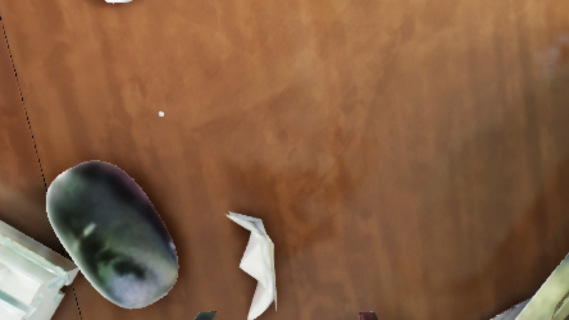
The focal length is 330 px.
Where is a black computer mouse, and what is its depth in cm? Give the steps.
Position in the image: (130, 265)
Edge pixels: (70, 169), (157, 299)
Apparent size = √((157 - 70)² + (299 - 169)²) = 156 px
Physical size ≈ 9.8 cm
Depth = focal length × physical size / apparent size = 330 × 9.8 / 156 = 20.7 cm
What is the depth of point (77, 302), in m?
0.239
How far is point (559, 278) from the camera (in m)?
0.216
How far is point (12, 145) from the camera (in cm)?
22.6
